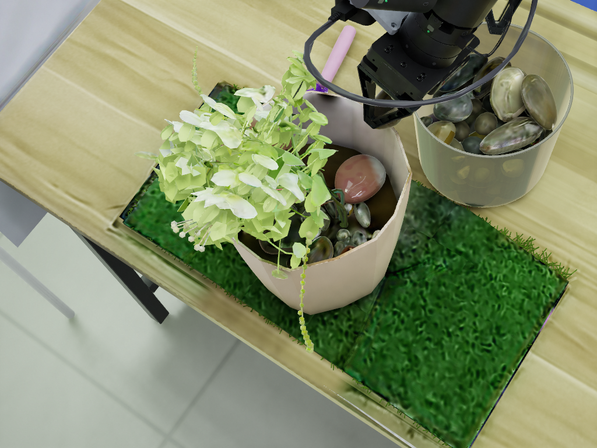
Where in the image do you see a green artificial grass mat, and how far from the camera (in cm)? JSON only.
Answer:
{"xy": [444, 343], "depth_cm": 97.0}

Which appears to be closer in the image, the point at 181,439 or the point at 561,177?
the point at 561,177

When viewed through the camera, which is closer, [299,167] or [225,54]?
[299,167]

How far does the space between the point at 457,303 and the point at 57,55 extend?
0.647 meters

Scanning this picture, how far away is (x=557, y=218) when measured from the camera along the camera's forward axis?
102.0 cm

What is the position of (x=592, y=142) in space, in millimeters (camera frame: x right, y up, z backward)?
(352, 97, -1054)

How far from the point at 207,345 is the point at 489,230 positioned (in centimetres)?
90.9

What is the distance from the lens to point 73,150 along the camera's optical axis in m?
1.149

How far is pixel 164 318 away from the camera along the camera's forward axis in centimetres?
182.3

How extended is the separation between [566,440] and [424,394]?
153mm

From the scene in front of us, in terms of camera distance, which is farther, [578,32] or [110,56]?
[110,56]

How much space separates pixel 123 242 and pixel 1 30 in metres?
0.349

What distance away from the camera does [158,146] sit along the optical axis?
44.65 inches

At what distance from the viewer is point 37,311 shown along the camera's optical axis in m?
1.876

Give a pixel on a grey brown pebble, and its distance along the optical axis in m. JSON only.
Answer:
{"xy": [519, 128], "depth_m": 0.961}

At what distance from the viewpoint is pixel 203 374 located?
5.809 feet

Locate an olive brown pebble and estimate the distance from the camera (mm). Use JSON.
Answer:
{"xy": [538, 101], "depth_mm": 959}

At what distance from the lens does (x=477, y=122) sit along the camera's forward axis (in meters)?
0.995

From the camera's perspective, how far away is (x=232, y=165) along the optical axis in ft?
2.492

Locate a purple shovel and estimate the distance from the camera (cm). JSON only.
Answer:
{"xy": [343, 45], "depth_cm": 113.5}

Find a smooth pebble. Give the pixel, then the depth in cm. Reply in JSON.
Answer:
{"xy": [368, 177], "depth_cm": 93.4}

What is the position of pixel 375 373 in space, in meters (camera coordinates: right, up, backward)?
(0.085, -0.164, -0.967)
